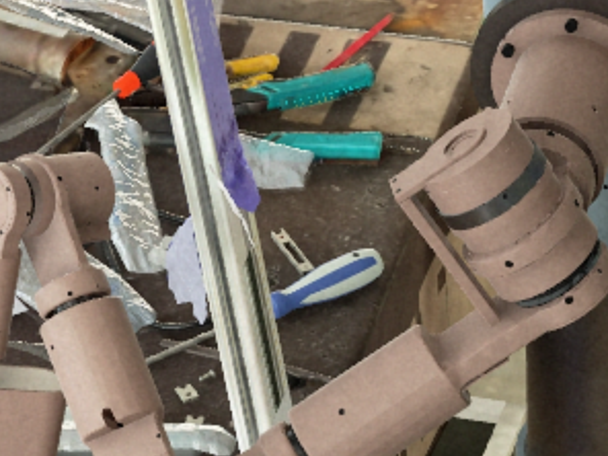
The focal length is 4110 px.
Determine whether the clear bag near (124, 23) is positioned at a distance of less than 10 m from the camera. Yep.
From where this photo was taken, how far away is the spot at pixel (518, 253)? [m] 3.00
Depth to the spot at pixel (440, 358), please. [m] 3.06
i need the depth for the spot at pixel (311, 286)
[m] 3.70
